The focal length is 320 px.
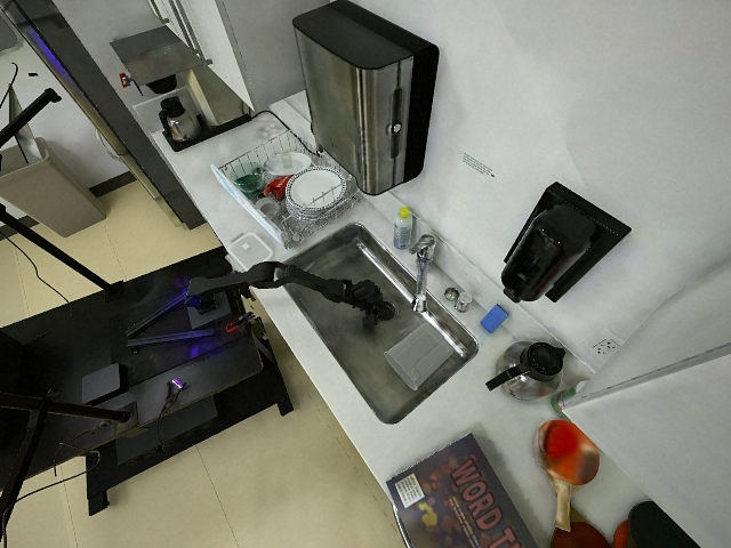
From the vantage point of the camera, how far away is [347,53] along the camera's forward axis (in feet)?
2.295

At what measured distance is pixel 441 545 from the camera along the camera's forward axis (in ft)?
2.470

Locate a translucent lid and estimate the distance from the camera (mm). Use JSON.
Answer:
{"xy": [256, 248], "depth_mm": 1314}

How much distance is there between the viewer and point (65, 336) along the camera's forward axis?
119.5cm

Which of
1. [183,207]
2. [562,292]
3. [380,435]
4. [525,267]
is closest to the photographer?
[525,267]

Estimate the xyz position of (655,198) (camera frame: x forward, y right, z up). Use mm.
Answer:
(540, 488, 128)

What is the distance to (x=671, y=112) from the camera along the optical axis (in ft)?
1.528

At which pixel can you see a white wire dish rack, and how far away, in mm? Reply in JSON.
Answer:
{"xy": [283, 242], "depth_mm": 1221}

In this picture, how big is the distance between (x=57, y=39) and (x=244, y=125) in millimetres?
809

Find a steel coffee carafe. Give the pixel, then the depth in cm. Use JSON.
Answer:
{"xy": [529, 362], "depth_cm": 86.5}

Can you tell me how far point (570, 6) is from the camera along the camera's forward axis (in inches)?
19.42

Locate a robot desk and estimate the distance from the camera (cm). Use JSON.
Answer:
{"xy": [240, 373], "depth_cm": 110.0}

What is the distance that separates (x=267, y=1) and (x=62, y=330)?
1.335 meters

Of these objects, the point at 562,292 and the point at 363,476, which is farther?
the point at 363,476

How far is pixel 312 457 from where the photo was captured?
65.08 inches

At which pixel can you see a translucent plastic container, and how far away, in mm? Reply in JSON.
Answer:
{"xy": [420, 353], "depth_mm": 1125}

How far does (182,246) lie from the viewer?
95.24 inches

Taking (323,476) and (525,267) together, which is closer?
(525,267)

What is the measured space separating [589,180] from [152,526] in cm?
220.0

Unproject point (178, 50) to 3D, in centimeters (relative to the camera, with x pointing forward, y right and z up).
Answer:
(139.6, -81.3, 97.2)

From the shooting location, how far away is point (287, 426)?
1734 millimetres

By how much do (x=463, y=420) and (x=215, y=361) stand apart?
84.6cm
